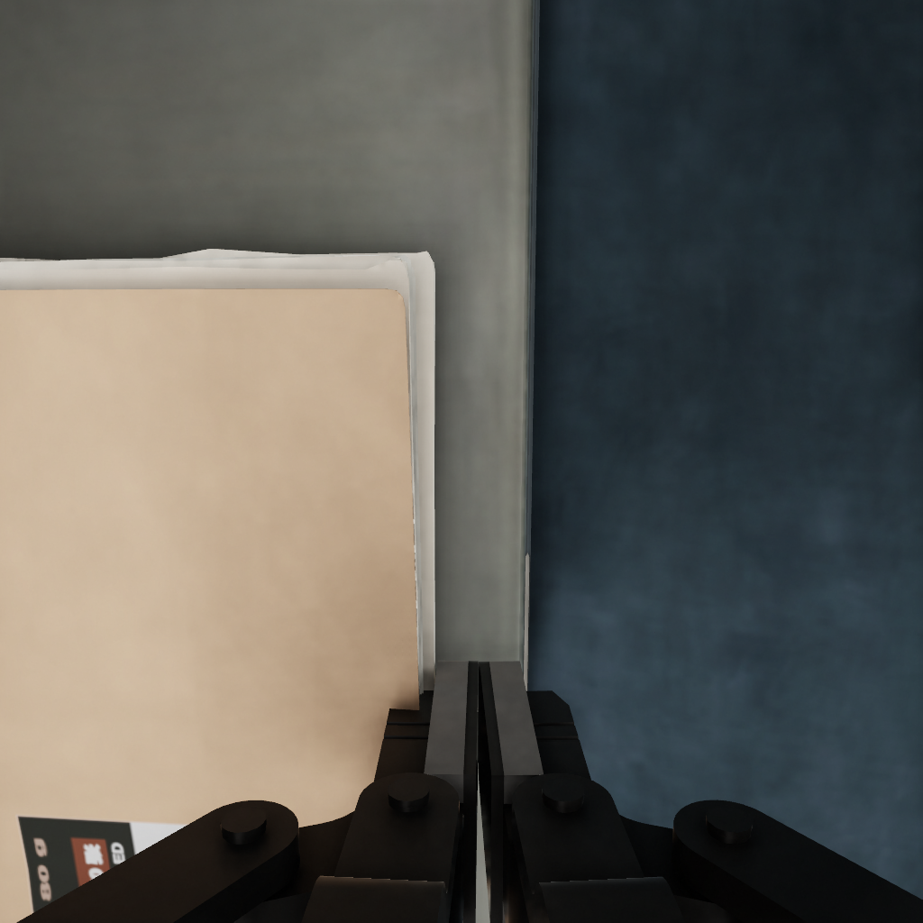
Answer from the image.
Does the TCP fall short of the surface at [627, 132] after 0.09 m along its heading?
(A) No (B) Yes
(A) No
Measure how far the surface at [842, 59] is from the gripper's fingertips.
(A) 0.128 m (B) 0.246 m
(A) 0.128 m
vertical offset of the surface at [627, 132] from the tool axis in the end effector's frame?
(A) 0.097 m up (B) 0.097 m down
(A) 0.097 m up
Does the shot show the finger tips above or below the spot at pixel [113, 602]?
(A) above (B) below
(B) below
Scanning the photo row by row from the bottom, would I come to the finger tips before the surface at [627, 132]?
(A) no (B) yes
(B) yes
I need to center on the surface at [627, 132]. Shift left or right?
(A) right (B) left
(A) right
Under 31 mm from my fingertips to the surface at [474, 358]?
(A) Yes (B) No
(B) No
